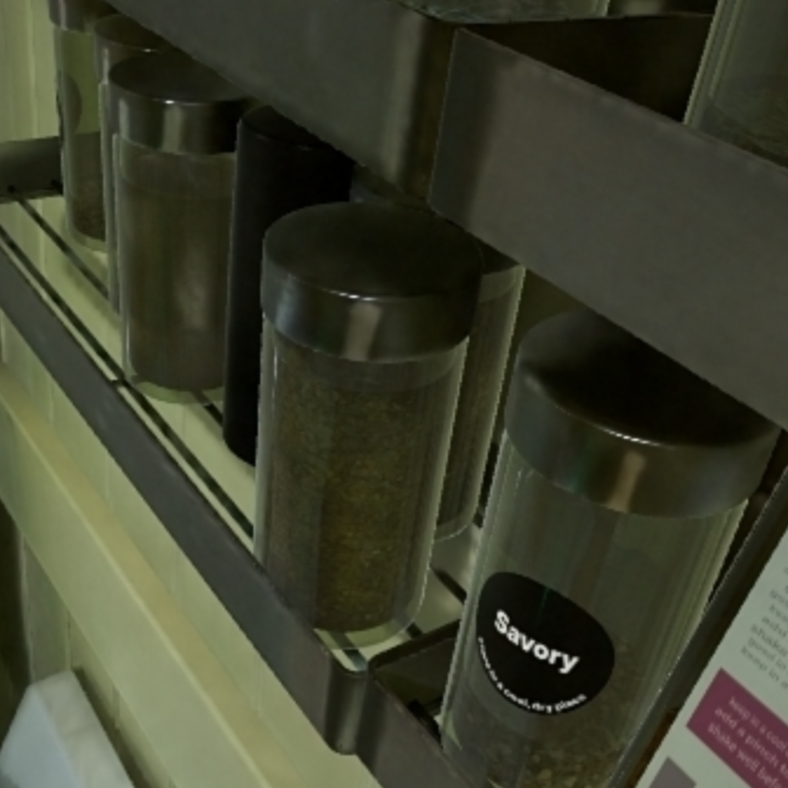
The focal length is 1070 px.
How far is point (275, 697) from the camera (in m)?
0.47
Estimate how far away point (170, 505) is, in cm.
28.1
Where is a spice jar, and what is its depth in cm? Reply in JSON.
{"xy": [371, 435], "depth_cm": 21.0}
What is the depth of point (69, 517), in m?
0.61
